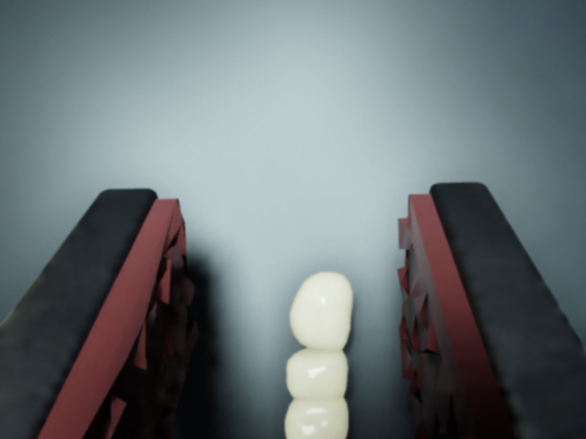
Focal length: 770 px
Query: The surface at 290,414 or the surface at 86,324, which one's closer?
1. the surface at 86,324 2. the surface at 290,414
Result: 1.
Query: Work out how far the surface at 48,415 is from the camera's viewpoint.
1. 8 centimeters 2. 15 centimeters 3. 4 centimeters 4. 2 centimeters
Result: 3.
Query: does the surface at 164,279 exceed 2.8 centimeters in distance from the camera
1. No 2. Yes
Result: 2.
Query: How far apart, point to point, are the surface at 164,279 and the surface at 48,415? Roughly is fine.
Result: 2 centimeters
